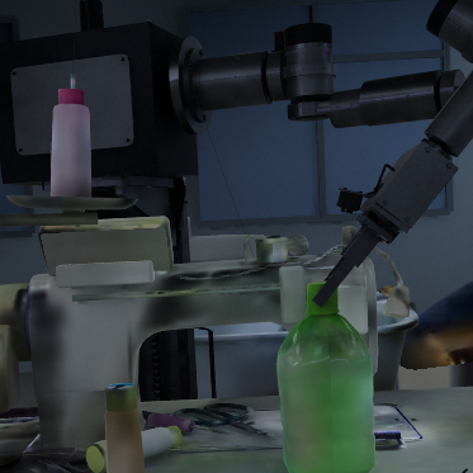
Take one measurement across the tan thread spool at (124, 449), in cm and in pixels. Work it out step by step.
True span: about 3.5 cm
Edge pixels: (106, 450), (143, 448)
Span in the image = sqrt((143 - 106)^2 + (450 - 448)^2) = 37 px
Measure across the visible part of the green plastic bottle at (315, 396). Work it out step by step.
True span: about 9.6 cm
Edge pixels: (280, 398), (372, 394)
Span in the image = sqrt((372 - 280)^2 + (398 - 394)^2) = 92 px
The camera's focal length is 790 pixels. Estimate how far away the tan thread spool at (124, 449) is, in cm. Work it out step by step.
Depth = focal length * true span / span in the image = 790 * 3.5 / 37 = 74.7 cm
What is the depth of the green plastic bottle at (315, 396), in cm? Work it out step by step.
Depth = focal length * true span / span in the image = 790 * 9.6 / 92 = 82.4 cm
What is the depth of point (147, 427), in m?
1.073
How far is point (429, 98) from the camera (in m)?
1.092
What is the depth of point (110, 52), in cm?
123.7
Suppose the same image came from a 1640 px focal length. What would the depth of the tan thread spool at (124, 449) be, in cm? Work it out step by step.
Depth = focal length * true span / span in the image = 1640 * 3.5 / 37 = 155.1 cm
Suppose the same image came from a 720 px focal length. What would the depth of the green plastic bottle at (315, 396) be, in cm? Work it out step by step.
Depth = focal length * true span / span in the image = 720 * 9.6 / 92 = 75.1 cm
